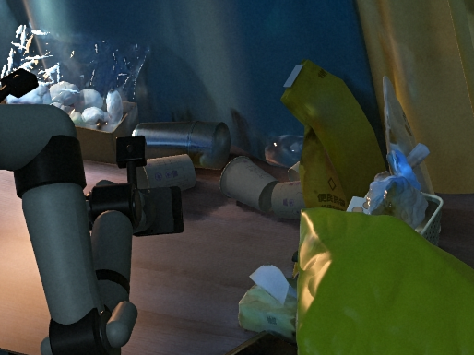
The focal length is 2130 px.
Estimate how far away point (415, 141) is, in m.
3.240
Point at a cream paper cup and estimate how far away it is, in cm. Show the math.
Location: (236, 183)
Edge pixels: (242, 202), (257, 166)
Apparent size = sqrt((257 - 242)^2 + (202 - 166)^2) = 39 px
Real size ≈ 6.3 cm
Distance = focal length * real size / apparent size = 2130 * 6.3 / 39 = 344.1 cm
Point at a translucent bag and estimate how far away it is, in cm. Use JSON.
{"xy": [403, 141], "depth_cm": 315.3}
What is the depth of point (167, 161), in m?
3.437
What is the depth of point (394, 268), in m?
2.831
